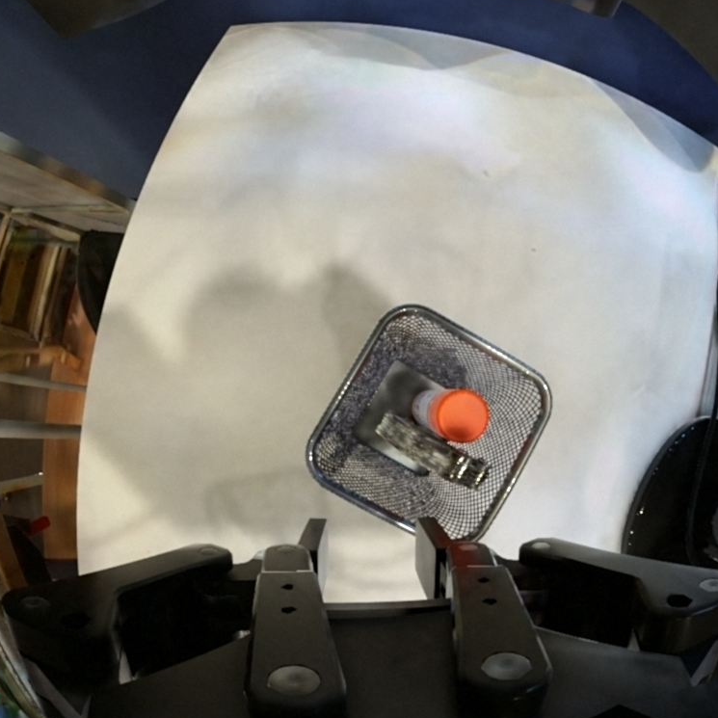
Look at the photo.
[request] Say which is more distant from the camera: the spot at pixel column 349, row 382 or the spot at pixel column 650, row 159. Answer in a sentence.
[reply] The spot at pixel column 650, row 159 is farther.
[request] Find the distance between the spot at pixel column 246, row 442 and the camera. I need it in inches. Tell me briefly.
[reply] 11.1 inches, roughly.
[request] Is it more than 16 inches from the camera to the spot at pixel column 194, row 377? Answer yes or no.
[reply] no
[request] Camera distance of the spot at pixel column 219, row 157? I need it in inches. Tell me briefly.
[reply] Looks like 12.1 inches.
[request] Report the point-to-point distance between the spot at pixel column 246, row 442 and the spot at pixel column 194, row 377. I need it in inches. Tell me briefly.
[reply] Approximately 2.7 inches.
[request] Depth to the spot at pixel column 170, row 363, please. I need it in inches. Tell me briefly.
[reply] Maybe 11.4 inches.
